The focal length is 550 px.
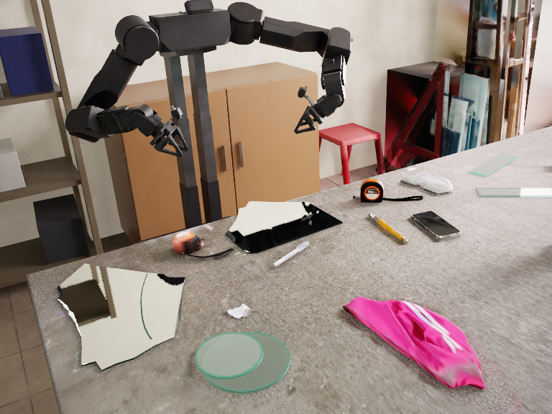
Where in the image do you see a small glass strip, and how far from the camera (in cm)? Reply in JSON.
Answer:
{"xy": [545, 193], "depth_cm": 164.1}

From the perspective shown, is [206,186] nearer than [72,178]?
Yes

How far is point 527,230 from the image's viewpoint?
145.5 cm

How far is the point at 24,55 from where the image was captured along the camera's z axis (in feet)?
7.703

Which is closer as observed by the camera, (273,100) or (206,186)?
(206,186)

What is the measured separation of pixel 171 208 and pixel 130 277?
1514 mm

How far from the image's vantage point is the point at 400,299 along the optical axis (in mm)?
1204

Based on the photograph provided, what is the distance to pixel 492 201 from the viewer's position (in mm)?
1624

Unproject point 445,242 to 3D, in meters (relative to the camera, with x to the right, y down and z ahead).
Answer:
(0.439, 0.092, 1.419)

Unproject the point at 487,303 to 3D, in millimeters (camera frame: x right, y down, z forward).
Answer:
(452, 206, 1173)

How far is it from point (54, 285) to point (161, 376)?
0.463 m

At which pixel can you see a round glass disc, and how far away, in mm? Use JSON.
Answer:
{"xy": [242, 347], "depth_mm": 1070}

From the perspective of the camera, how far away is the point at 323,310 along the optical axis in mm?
1183

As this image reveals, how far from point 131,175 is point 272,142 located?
782 mm

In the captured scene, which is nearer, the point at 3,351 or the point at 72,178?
the point at 3,351

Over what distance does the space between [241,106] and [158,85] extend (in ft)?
1.518

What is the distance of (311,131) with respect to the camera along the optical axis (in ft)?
10.164

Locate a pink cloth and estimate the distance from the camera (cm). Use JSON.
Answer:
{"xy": [422, 331], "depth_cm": 106.9}

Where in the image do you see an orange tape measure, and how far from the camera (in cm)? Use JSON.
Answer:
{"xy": [191, 241], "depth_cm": 142.1}

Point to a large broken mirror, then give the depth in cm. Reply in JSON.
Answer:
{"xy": [139, 311], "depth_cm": 120.7}

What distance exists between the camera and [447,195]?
1.677 metres

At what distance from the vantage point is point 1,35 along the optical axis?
2.335 metres
